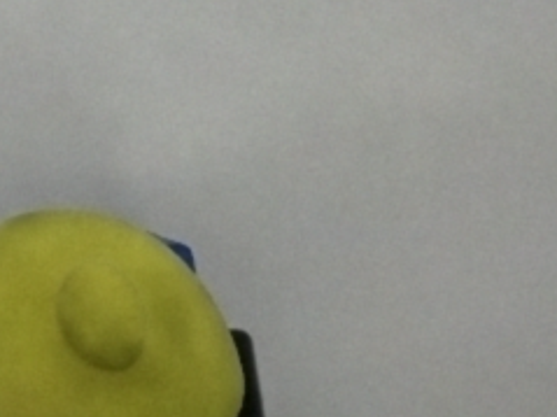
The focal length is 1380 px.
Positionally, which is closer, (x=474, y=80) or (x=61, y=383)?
(x=61, y=383)

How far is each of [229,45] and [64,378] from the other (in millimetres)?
151

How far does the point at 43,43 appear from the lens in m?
0.271

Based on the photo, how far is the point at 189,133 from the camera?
0.279m

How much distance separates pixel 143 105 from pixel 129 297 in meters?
0.145

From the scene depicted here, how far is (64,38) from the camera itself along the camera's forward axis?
10.72 inches

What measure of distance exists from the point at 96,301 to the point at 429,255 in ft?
0.543

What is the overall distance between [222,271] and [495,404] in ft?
0.211

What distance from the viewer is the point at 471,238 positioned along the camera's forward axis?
0.963ft

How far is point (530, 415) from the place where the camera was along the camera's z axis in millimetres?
297

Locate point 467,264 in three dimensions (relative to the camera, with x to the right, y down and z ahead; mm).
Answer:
(39, 12, 293)

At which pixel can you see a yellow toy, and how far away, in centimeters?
(92,338), 13.4 centimeters

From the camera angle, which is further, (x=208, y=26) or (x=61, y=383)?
(x=208, y=26)

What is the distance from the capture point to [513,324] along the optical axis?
0.296 meters

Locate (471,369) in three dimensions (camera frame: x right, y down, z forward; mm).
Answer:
(40, 33, 294)

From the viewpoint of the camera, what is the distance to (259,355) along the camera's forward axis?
0.284 metres

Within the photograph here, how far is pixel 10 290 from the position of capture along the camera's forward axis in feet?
0.470
